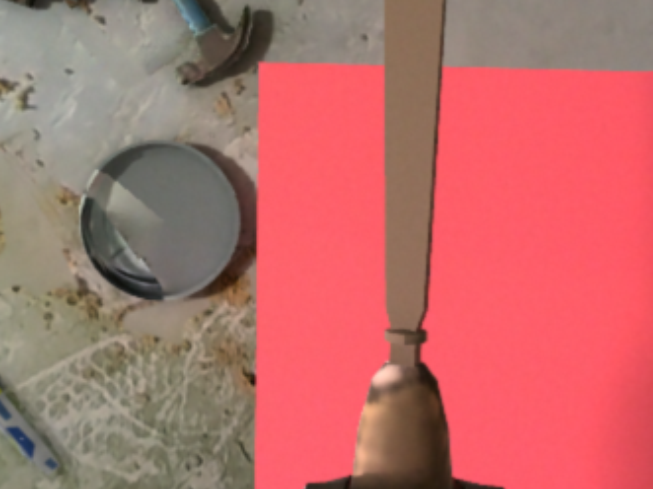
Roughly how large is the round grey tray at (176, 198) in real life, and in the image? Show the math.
True size ≈ 17.8 cm
Opposite edges: (78, 219), (240, 219)
Size in the image = 240 - 78 = 162 px
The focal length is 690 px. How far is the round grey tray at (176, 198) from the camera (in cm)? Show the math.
Distance = focal length · true size / size in the image = 690 · 17.8 / 162 = 75.8 cm
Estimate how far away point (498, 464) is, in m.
0.32
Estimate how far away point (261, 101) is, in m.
0.30
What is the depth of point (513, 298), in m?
0.31
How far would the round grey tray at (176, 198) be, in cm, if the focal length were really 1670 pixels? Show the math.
Distance = focal length · true size / size in the image = 1670 · 17.8 / 162 = 183.5 cm
